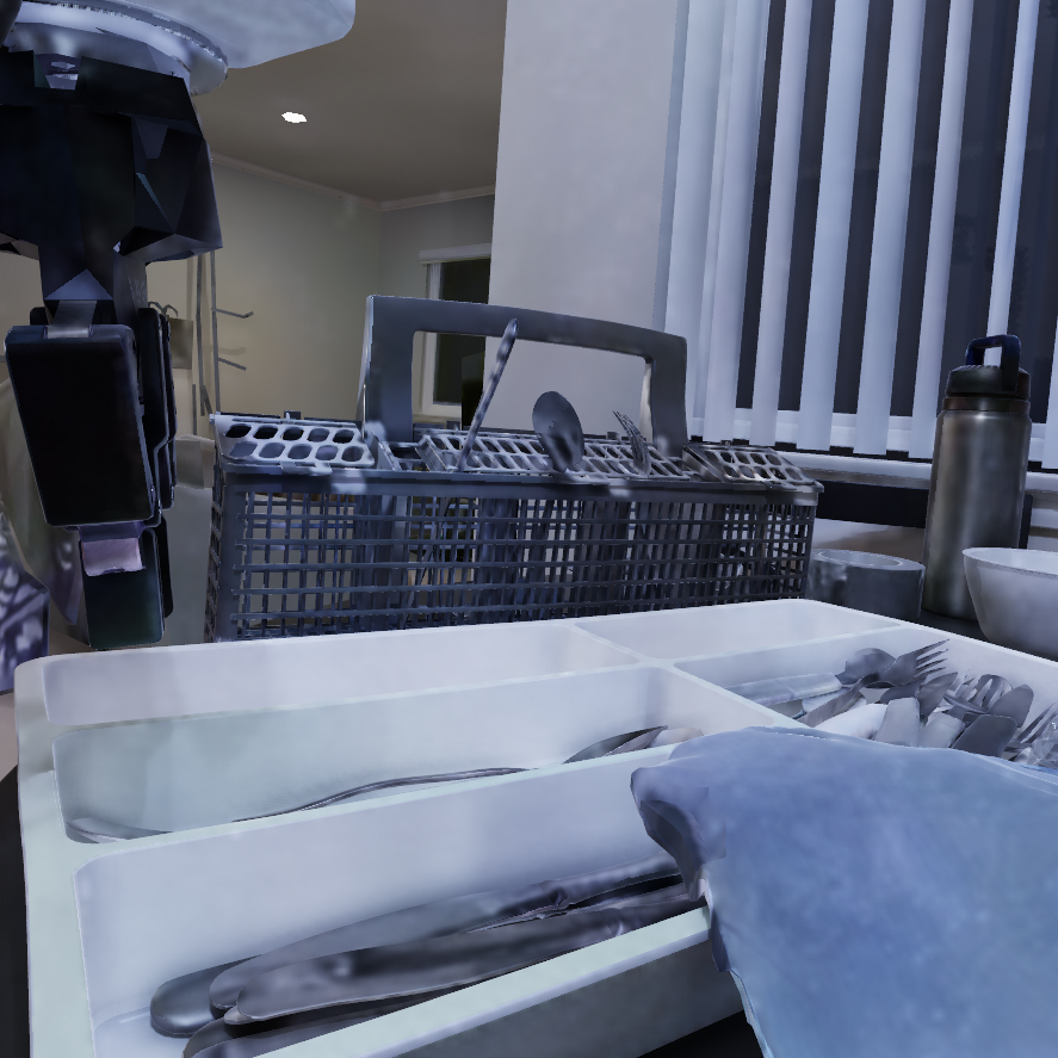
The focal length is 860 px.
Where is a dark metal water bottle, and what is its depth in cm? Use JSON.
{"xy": [967, 508], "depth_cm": 82.2}
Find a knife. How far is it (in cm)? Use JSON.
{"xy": [339, 981], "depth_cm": 21.8}
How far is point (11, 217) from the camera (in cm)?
23.8
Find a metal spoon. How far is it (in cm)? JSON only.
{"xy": [557, 434], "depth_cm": 56.7}
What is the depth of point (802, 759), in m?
0.264
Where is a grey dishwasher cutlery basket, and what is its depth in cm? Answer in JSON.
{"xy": [383, 433], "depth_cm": 57.9}
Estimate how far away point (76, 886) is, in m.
0.210
